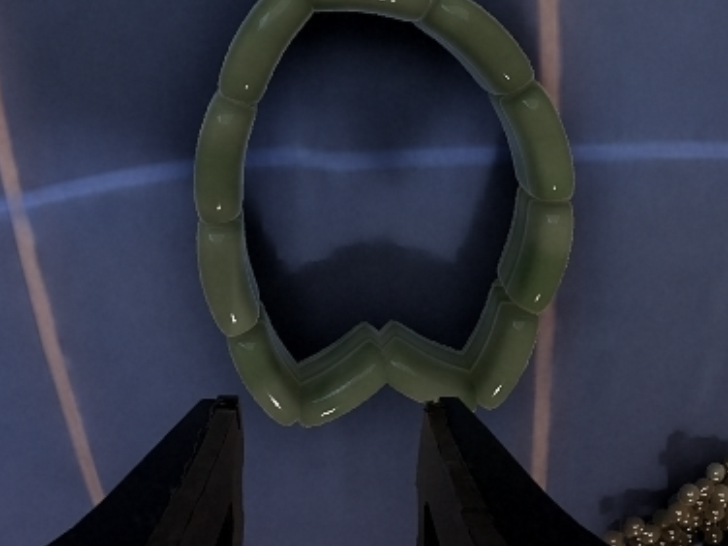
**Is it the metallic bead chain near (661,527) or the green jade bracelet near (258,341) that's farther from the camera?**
The metallic bead chain.

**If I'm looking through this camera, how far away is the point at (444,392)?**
11.9 centimeters.

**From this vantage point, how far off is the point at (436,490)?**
8.0 centimeters.

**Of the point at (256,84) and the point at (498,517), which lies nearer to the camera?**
The point at (498,517).

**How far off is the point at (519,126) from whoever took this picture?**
10.5 centimeters.

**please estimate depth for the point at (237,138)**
10.1 centimeters.

